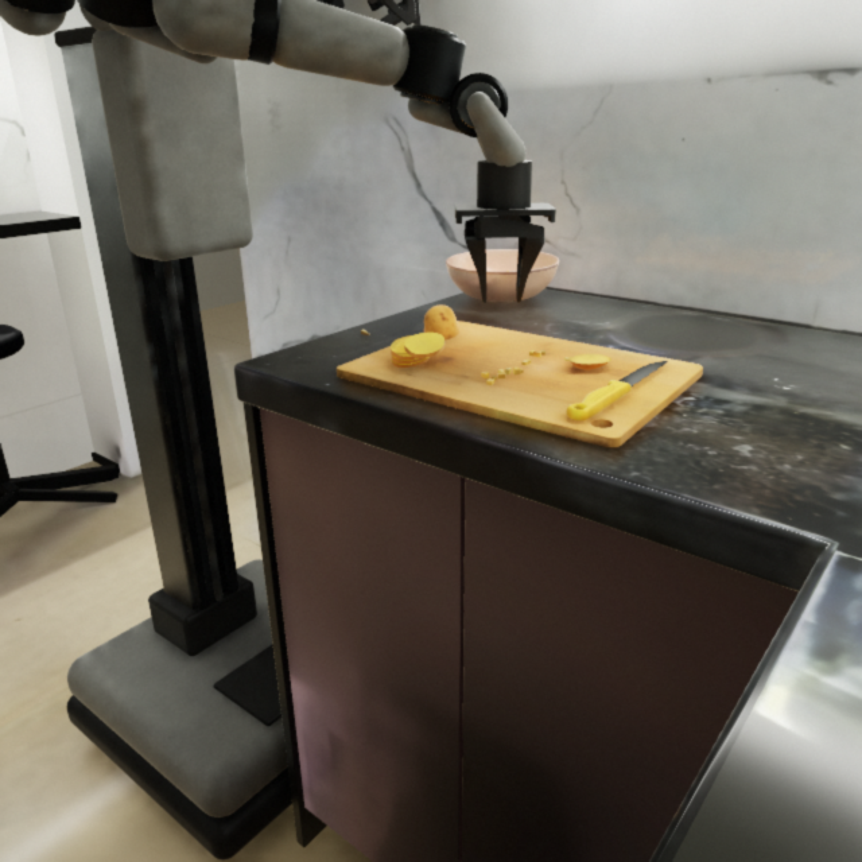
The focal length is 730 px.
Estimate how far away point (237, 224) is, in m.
1.062
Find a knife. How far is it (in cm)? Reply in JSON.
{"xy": [625, 384], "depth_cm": 70.6}
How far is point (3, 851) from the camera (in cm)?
120.2
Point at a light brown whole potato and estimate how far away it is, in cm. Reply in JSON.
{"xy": [445, 319], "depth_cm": 88.2}
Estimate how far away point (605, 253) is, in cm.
109.9
